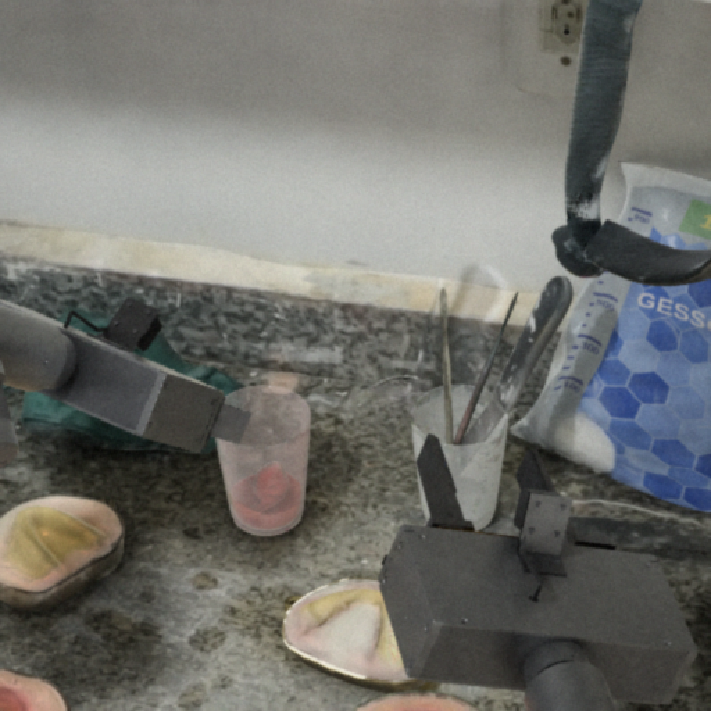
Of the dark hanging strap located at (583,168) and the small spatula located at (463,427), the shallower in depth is the dark hanging strap.
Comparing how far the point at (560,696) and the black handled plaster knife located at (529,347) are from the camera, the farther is the black handled plaster knife located at (529,347).
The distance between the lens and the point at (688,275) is 4.6 feet.
